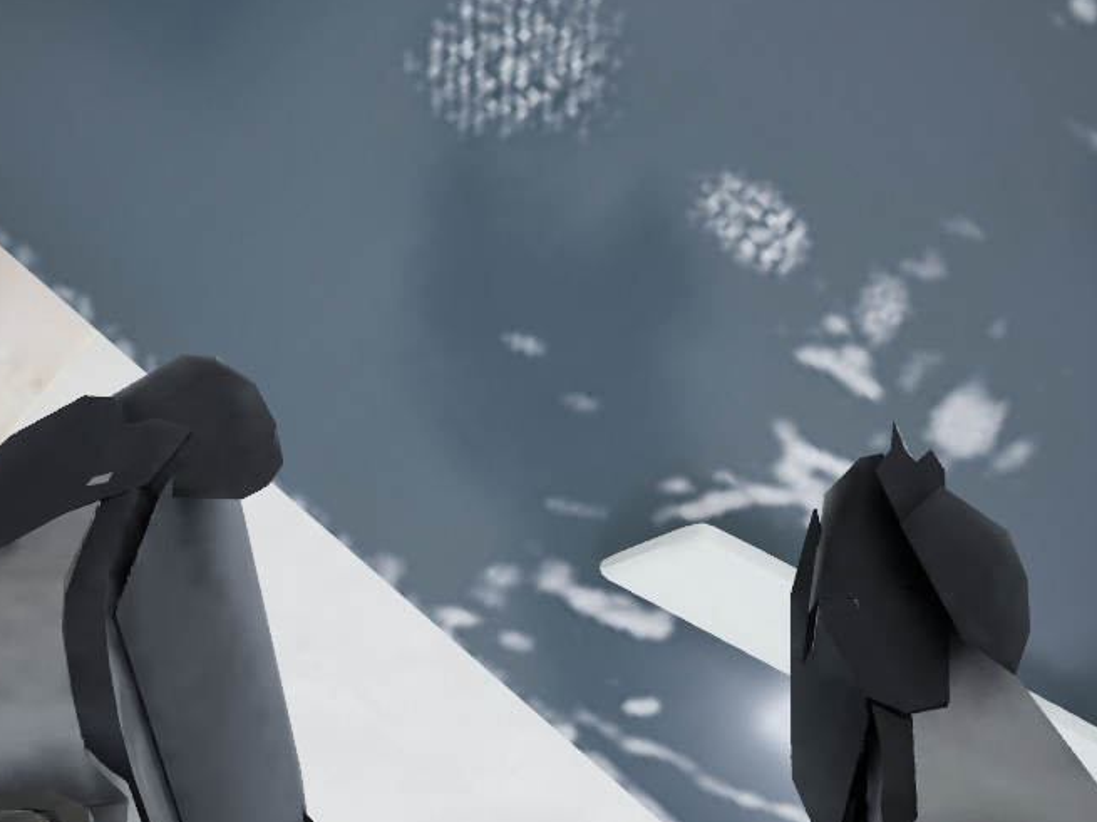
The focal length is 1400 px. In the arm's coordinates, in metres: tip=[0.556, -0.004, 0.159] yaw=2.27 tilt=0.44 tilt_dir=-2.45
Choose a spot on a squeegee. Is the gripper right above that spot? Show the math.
Squeegee: at (699, 578)
Going straight down, the gripper lands at: (552, 289)
Offset right in the image: about 0.027 m
Offset up in the image: about -0.058 m
Image right, in the arm's axes = (cos(yaw), sin(yaw)) = (cos(2.27), sin(2.27)) = (-0.644, 0.765)
Image up, in the arm's axes = (-sin(yaw), cos(yaw)) = (-0.765, -0.644)
Move = offset right * image right + offset up * image up = 0.027 * (-0.644, 0.765) + (-0.058) * (-0.765, -0.644) = (0.027, 0.058) m
New position = tip + move = (0.556, -0.004) + (0.027, 0.058) = (0.583, 0.054) m
Distance to move = sqrt(0.027^2 + 0.058^2) = 0.064 m
Lined up (within 0.02 m)? 0.064 >= 0.02, so no
